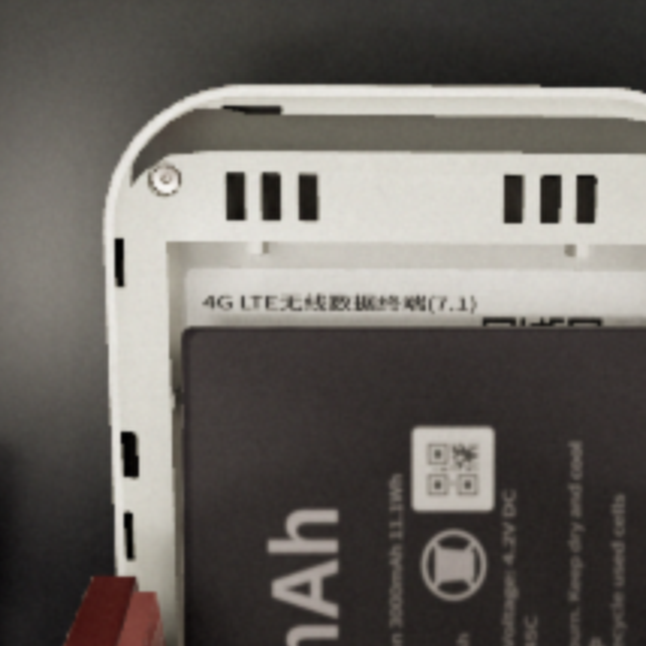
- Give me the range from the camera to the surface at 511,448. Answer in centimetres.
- Approximately 10 cm
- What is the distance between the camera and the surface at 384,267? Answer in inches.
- Approximately 4 in
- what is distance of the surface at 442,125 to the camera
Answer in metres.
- Approximately 0.11 m
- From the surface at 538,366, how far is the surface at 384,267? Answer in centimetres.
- Approximately 2 cm
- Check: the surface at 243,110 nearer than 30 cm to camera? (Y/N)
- Y
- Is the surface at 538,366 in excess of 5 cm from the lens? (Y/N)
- Y
